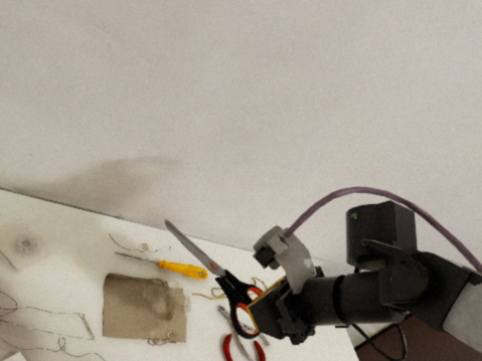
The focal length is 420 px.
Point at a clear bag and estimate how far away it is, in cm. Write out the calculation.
Location: (25, 253)
Edges: (2, 258), (33, 229)
Apparent span = √((33 - 2)² + (258 - 229)²) = 42 px
Physical span ≈ 6.0 cm
Depth = focal length · physical span / apparent span = 420 · 6.0 / 42 = 60.0 cm
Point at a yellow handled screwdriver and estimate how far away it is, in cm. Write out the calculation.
Location: (183, 269)
Edges: (114, 252), (208, 275)
Apparent span = √((208 - 114)² + (275 - 252)²) = 97 px
Physical span ≈ 15.8 cm
Depth = focal length · physical span / apparent span = 420 · 15.8 / 97 = 68.4 cm
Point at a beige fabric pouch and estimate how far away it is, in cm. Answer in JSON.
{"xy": [148, 314], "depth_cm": 60.6}
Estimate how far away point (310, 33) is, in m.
0.516
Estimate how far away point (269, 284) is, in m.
0.810
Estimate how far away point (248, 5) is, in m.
0.476
